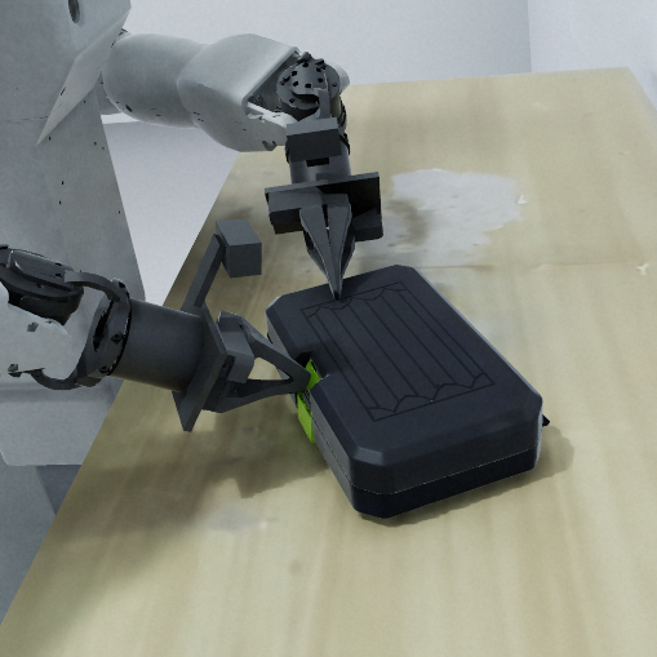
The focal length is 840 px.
> Which is closest to the camera between the surface at (159,376) and the surface at (443,263)?
surface at (159,376)
> From the camera's point of view, is the surface at (513,223) or the surface at (258,536) farther away?
surface at (513,223)
> In terms of distance from the camera, does the surface at (620,438) exceed the surface at (515,132)? (Y/N)
N
> What's the z-distance of the surface at (470,412) from the camera (centimeters)? Digits only.
58.5
